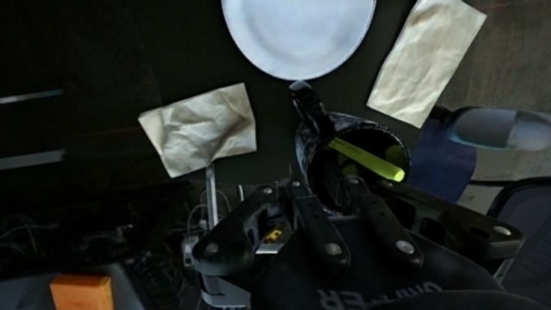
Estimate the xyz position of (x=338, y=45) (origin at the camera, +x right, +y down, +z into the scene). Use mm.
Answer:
(86, -149, 264)

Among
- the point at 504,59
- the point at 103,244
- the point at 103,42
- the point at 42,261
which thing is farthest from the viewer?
the point at 42,261

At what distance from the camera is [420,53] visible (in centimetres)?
27.7

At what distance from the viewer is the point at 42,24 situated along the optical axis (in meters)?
0.812

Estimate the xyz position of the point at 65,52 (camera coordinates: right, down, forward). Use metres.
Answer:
(-0.922, -0.448, 0.850)

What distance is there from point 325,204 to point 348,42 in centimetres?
22.1

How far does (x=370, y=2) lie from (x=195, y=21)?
22.5cm

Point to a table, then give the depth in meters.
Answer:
(211, 193), 0.284 meters

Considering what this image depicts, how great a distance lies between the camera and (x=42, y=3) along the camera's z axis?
78.9cm

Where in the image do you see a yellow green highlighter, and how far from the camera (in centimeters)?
(387, 172), 16.7 centimeters

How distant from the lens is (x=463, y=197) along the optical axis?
3.945 ft

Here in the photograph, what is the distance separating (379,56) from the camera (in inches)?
10.91

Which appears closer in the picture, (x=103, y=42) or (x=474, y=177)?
(x=103, y=42)

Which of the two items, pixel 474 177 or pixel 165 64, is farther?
pixel 474 177

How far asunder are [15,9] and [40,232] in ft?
3.828

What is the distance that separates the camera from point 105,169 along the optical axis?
40.84 inches

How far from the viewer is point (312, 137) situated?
17.9cm

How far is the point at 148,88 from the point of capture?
2.996ft

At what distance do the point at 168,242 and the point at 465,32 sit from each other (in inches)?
59.68

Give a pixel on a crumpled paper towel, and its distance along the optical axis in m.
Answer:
(187,138), 0.295 m
